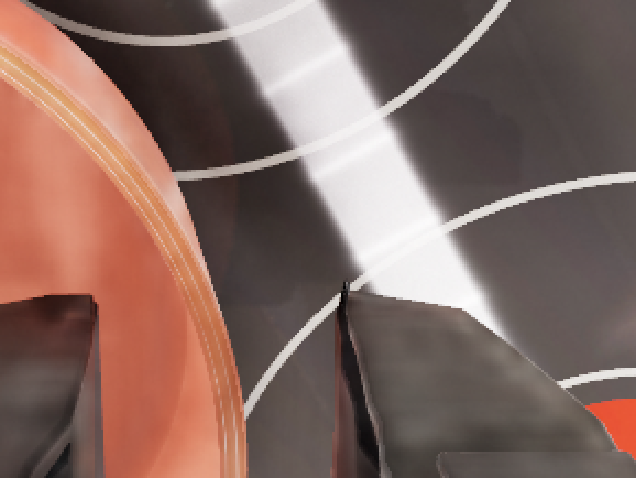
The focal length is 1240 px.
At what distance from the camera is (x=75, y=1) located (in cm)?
13.1

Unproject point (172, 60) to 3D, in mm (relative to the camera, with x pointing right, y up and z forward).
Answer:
(-16, 19, 134)

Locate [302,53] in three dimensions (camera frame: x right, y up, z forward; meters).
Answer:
(-0.002, 0.020, 0.134)

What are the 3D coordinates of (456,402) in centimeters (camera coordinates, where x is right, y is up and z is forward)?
(1.0, -1.1, 8.7)

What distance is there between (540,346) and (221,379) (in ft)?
0.195

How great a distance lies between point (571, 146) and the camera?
140 mm

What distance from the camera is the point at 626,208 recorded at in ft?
0.466

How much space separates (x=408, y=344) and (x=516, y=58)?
0.050 metres

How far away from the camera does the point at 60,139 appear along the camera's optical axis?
13.1 centimetres

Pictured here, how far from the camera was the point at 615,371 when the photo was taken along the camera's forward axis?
0.485 feet

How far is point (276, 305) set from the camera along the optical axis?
0.468 feet

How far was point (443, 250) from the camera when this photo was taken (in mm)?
142

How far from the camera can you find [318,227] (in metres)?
0.140

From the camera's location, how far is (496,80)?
13.7 cm
